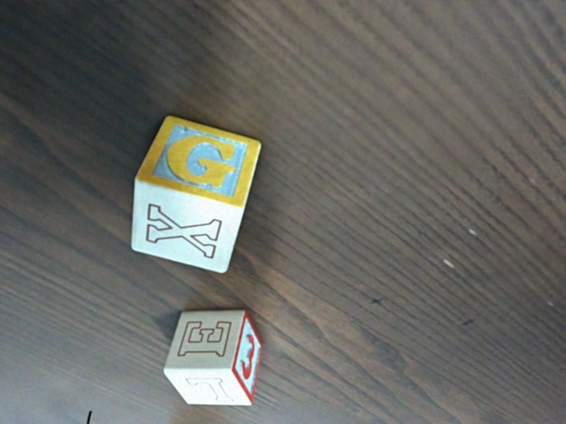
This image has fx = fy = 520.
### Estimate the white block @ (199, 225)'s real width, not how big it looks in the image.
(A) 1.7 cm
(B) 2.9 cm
B

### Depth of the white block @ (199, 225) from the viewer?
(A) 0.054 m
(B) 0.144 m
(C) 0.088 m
B

